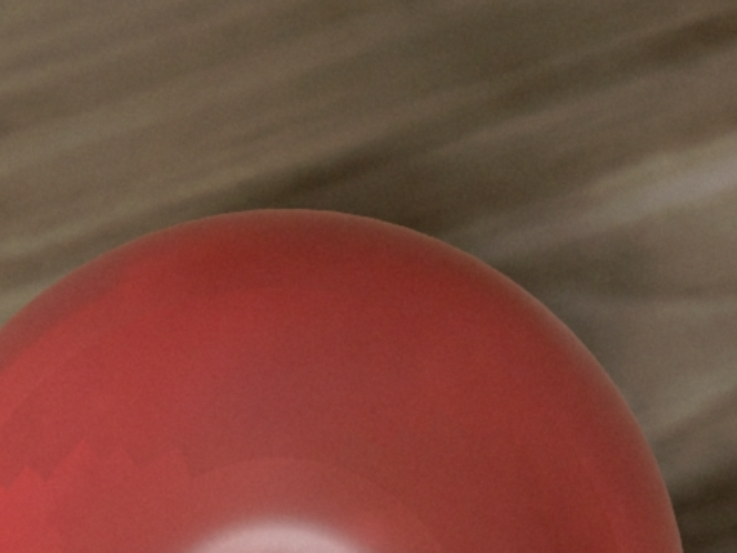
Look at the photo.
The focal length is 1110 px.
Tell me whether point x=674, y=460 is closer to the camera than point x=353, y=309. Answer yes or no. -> no
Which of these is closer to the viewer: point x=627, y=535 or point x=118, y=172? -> point x=627, y=535
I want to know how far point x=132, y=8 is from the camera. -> 16.0 cm
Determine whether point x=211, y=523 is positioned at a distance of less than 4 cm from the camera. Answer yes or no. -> no
